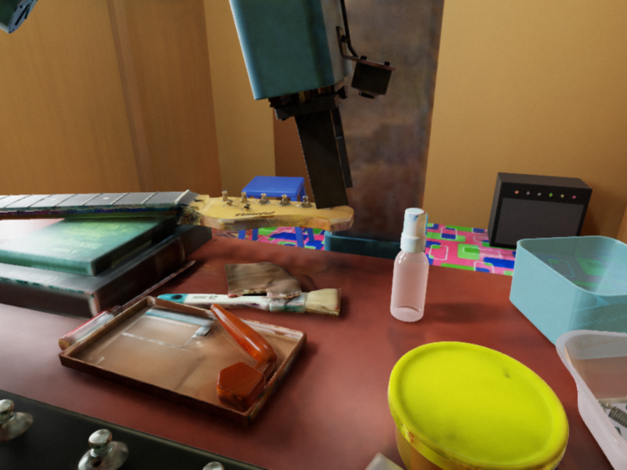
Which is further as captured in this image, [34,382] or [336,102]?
[34,382]

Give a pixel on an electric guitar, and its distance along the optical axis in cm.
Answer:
(48,205), 45.1 cm

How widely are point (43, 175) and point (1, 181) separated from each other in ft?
0.61

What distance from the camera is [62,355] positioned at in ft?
1.01

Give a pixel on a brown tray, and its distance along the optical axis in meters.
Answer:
[180,355], 0.318 meters

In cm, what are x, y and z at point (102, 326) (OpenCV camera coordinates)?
(-17.6, 7.7, 34.1)

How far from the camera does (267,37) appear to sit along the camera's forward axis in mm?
205

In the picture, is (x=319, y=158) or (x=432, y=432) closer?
(x=432, y=432)

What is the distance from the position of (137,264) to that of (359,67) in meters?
0.28

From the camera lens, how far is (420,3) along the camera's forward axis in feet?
1.40

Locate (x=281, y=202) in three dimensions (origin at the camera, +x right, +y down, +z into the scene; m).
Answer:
(-0.036, -0.038, 0.459)

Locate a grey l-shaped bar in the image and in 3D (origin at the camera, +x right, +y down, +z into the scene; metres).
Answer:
(167, 314), at (-0.131, 0.072, 0.365)

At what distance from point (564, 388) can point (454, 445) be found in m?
0.14

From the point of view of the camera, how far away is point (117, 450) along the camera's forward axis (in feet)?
0.69

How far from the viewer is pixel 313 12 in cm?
19.8

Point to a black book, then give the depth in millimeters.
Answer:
[128, 280], 389 millimeters

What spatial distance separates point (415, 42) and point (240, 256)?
0.32 m

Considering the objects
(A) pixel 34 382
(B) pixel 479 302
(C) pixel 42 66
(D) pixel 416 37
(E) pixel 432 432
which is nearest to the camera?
(E) pixel 432 432

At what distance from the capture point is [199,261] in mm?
475

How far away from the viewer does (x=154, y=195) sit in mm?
470

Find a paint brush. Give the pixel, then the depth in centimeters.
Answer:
(312, 302), 37.4 centimeters

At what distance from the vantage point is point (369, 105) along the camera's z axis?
1.582ft
